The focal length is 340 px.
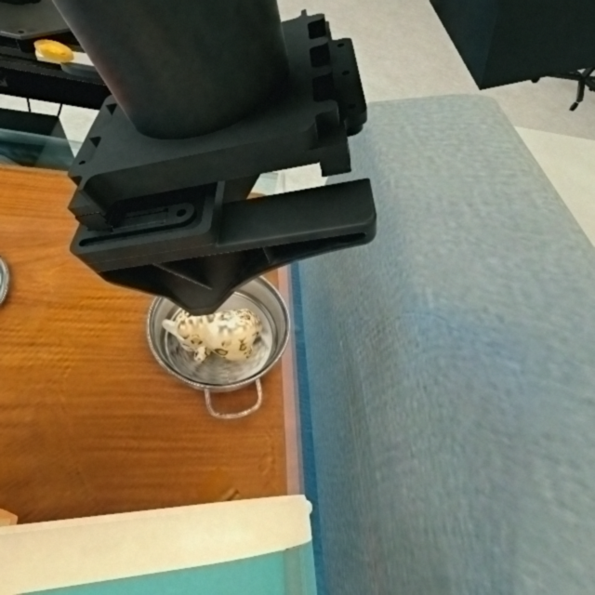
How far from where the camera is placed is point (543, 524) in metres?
0.171

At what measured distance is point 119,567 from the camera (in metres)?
0.071

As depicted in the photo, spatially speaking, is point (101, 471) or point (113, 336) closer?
point (101, 471)

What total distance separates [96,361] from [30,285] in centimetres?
8.3

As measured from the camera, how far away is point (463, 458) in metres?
0.201

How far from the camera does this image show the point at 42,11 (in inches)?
13.05

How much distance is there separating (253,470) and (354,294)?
0.633 feet

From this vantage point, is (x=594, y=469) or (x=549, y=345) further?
(x=549, y=345)

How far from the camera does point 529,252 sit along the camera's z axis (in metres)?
0.236

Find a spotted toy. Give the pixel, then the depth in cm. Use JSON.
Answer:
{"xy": [245, 325], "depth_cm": 24.0}

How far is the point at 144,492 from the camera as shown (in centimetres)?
20.6

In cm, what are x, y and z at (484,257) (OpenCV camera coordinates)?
(13.5, -2.9, 24.7)

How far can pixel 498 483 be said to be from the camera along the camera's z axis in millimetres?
185

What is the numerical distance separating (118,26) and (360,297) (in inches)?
11.26

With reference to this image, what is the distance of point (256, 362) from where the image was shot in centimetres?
26.1

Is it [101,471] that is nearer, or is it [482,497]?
[482,497]

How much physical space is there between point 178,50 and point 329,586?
1.462ft

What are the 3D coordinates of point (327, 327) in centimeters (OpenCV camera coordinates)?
(3.6, 3.6, 41.5)
